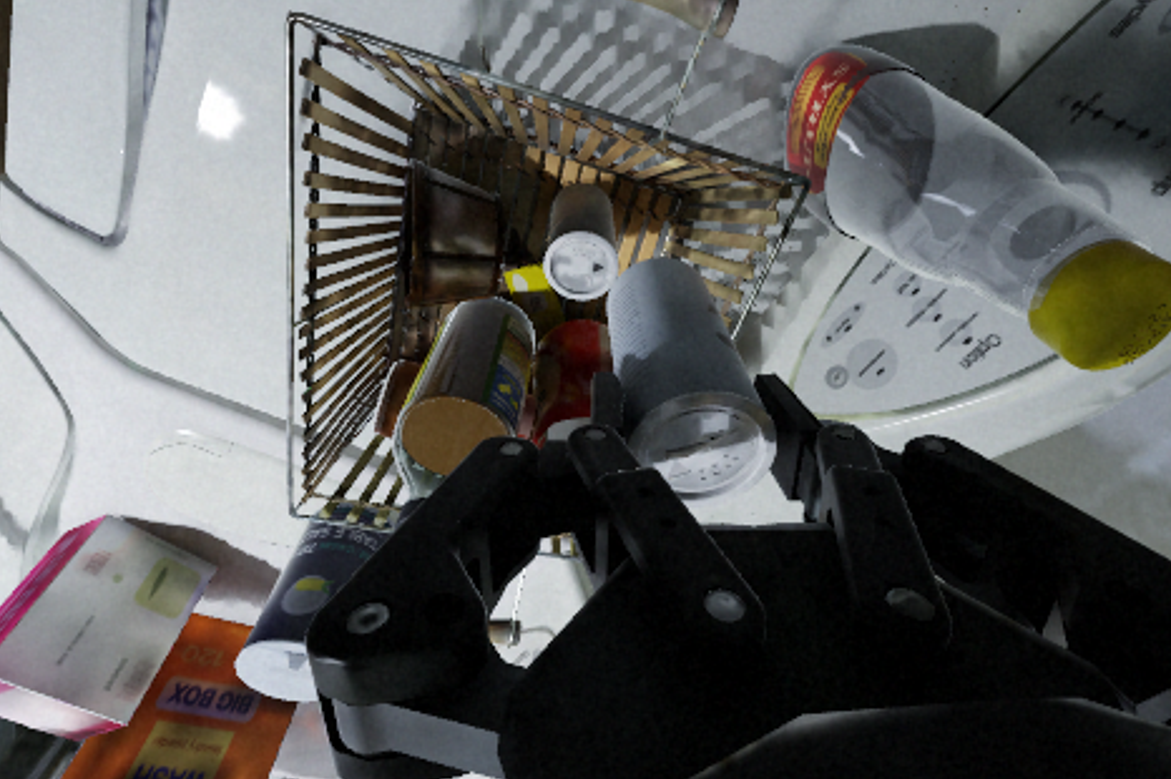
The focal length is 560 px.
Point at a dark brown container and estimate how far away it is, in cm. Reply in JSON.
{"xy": [468, 255], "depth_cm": 32.5}
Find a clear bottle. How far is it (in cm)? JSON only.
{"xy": [860, 114], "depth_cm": 27.1}
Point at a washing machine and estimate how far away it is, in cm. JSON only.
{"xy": [16, 410], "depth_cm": 51.1}
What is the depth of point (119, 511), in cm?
52.3
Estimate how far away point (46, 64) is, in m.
0.377
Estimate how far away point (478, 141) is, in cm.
35.8
